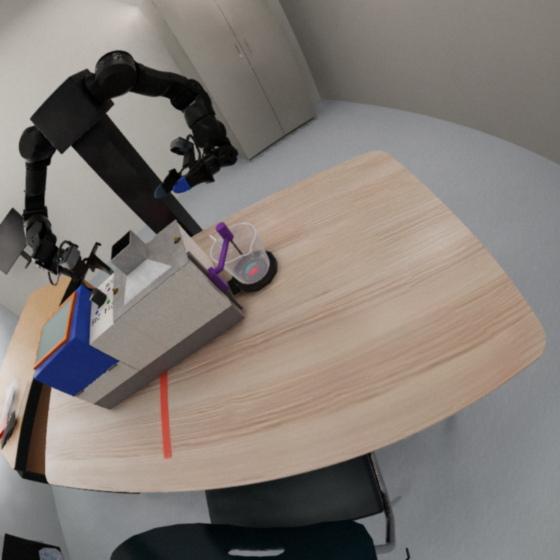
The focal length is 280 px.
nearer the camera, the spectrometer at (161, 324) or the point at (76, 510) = spectrometer at (161, 324)
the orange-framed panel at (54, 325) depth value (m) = 0.392
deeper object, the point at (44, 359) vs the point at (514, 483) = point at (514, 483)
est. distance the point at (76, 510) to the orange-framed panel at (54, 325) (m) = 1.926
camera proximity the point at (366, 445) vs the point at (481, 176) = point at (366, 445)
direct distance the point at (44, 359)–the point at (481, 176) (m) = 2.113
